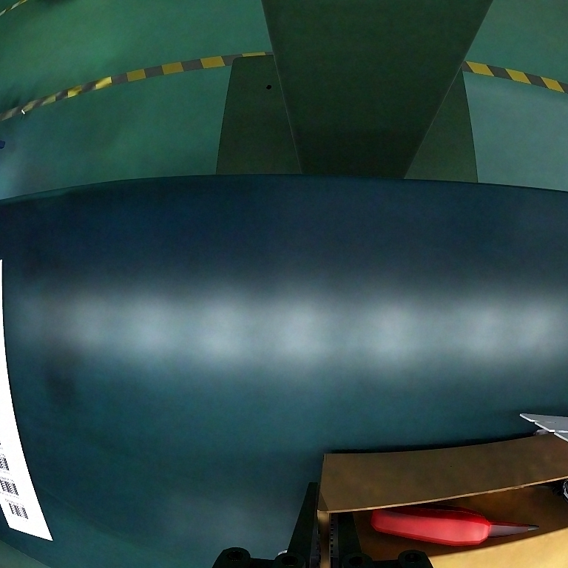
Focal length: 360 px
right shift needed to reach the white label sheet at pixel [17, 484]?

No.

depth of the white label sheet

197 millimeters.

up or down, tool frame, gripper line to the white label sheet, how far

59 millimeters down.

